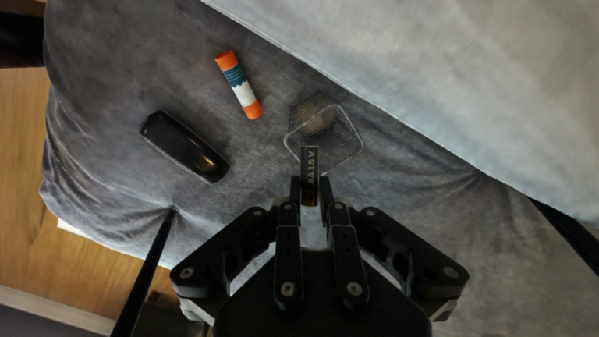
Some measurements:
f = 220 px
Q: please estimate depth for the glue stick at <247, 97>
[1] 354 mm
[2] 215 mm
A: 1
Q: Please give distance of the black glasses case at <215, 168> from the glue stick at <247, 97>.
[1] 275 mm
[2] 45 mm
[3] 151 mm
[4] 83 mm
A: 3
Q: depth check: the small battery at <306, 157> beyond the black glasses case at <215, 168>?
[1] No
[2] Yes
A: 1
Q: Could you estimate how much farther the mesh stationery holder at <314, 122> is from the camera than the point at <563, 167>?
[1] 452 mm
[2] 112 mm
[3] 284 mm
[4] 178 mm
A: 4
